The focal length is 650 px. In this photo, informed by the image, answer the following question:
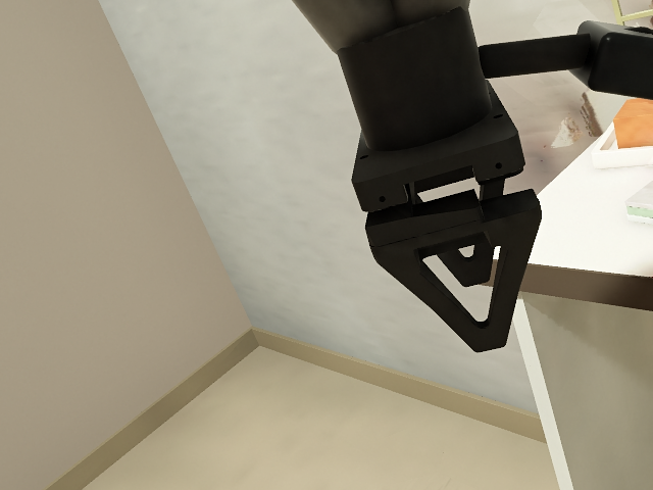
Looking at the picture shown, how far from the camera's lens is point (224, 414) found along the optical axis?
184.4 cm

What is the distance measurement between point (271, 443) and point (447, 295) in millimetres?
1476

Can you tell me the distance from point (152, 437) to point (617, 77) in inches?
72.47

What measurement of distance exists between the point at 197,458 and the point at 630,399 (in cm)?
122.3

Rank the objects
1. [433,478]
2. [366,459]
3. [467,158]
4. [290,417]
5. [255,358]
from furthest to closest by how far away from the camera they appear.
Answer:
[255,358]
[290,417]
[366,459]
[433,478]
[467,158]

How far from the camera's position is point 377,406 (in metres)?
1.643

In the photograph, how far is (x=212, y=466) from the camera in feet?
5.455

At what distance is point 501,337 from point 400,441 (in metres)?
1.285

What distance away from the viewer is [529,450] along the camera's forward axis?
4.424ft

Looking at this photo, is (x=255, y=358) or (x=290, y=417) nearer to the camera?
(x=290, y=417)

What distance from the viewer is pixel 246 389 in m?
1.922

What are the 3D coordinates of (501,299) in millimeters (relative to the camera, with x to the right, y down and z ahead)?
(75, 23, 278)

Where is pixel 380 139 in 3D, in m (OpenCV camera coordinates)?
(0.022, -0.044, 0.271)

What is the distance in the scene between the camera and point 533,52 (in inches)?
10.38

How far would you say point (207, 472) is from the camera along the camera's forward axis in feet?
5.408

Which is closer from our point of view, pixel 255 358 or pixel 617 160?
pixel 617 160

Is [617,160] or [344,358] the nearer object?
[617,160]

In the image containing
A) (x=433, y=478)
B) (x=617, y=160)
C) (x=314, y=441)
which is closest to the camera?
(x=617, y=160)

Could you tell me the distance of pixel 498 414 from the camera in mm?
1411

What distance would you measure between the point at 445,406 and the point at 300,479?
380mm

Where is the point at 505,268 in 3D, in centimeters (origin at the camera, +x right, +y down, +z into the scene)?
(7.3, 1.0, 26.5)

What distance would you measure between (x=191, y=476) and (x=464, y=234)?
5.175 ft

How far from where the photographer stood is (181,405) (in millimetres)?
1949
